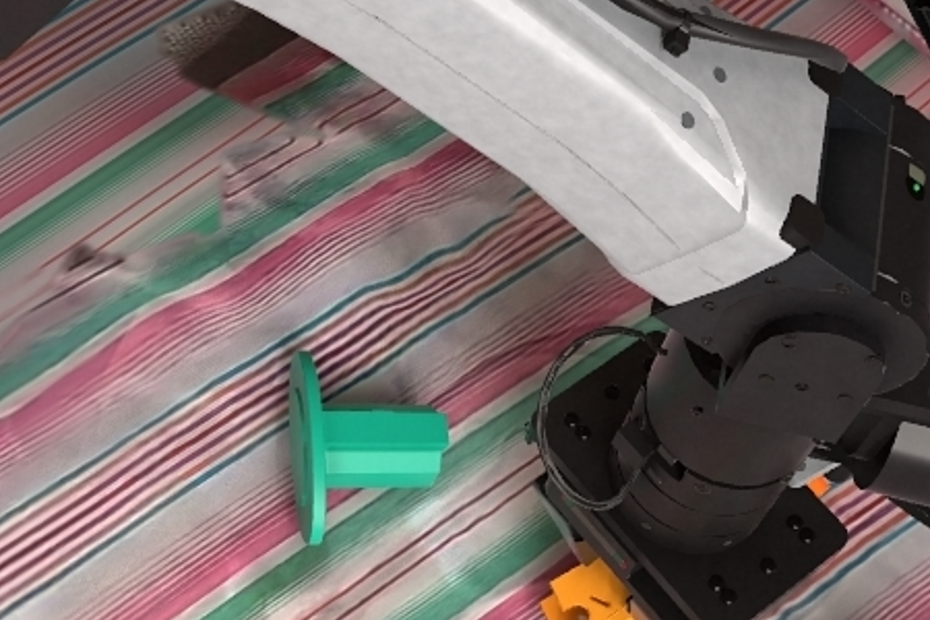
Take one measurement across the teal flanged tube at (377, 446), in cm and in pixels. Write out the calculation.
Real span ≈ 6.4 cm
Edges: (289, 446), (448, 446)
Span in pixels = 448 - 289 = 159 px
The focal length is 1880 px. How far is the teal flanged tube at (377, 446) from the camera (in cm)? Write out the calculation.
Depth = focal length · real span / span in pixels = 1880 · 6.4 / 159 = 75.7 cm
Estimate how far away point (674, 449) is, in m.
0.588
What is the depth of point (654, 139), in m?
0.452
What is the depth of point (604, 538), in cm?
64.9
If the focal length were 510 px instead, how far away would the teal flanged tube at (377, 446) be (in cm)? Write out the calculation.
Depth = focal length · real span / span in pixels = 510 · 6.4 / 159 = 20.5 cm
